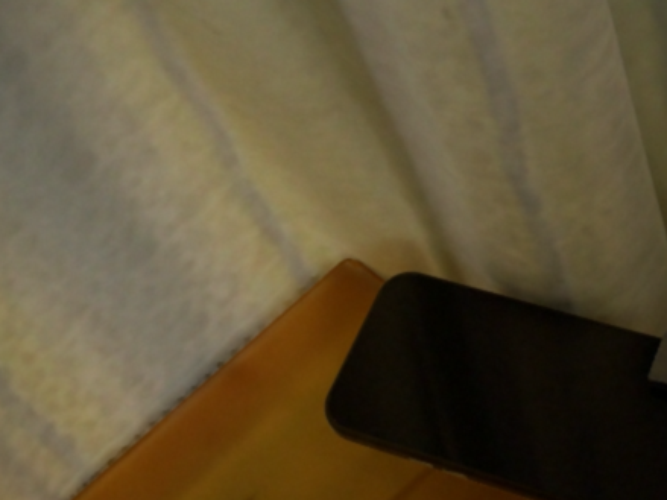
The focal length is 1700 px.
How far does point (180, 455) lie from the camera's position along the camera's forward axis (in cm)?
81.7

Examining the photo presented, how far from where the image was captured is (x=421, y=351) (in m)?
0.70

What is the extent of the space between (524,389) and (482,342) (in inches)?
1.13

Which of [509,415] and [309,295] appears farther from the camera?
[309,295]

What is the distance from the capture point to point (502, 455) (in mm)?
668

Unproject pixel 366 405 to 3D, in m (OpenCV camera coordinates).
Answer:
(0.014, 0.063, 0.695)

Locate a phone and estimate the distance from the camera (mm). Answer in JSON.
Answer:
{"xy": [538, 392], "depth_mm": 680}

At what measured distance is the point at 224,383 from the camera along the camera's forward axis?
0.83 m

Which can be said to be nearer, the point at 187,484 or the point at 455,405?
the point at 455,405

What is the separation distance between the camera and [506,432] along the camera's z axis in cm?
67.3

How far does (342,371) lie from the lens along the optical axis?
706mm

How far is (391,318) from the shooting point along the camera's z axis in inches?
28.15

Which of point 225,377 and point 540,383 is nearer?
point 540,383

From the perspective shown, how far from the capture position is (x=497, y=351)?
0.69 meters

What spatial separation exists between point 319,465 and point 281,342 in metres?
0.07

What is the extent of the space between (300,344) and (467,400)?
16.8 centimetres

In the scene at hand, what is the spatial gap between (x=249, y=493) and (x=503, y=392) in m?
0.17

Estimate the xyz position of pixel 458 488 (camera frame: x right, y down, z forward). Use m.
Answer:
(0.056, 0.108, 0.774)
